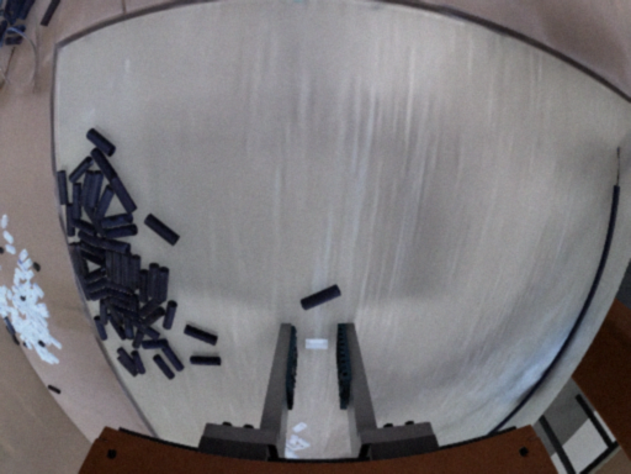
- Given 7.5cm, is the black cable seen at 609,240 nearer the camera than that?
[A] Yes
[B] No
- B
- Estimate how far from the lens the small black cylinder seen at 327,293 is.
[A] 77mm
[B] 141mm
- B
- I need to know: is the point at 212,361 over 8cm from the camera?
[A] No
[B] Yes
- B
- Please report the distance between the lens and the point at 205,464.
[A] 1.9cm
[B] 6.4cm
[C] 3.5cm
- B
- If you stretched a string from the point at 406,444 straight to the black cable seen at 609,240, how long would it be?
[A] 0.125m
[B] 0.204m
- B
